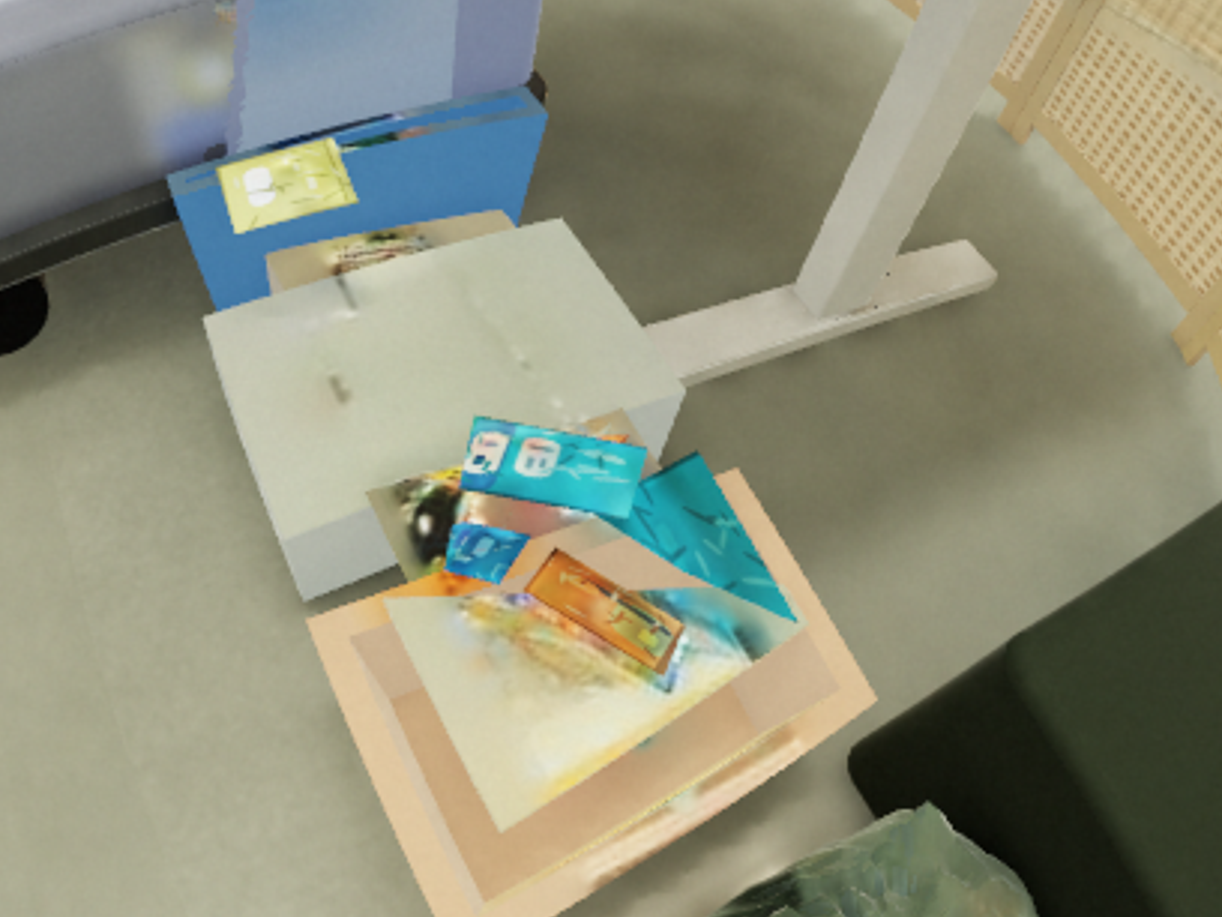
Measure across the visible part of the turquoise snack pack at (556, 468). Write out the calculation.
Real size ≈ 11.5 cm
Edge pixels: (467, 452), (637, 483)
Size in the image = √((637 - 467)² + (483 - 452)²) = 173 px
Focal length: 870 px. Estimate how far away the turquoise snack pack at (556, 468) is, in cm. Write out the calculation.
Depth = focal length · real size / size in the image = 870 · 11.5 / 173 = 57.8 cm
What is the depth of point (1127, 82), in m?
1.004
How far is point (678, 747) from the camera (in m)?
0.678
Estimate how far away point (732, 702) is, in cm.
70.3
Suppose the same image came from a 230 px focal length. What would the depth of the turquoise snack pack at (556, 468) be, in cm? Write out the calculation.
Depth = focal length · real size / size in the image = 230 · 11.5 / 173 = 15.3 cm
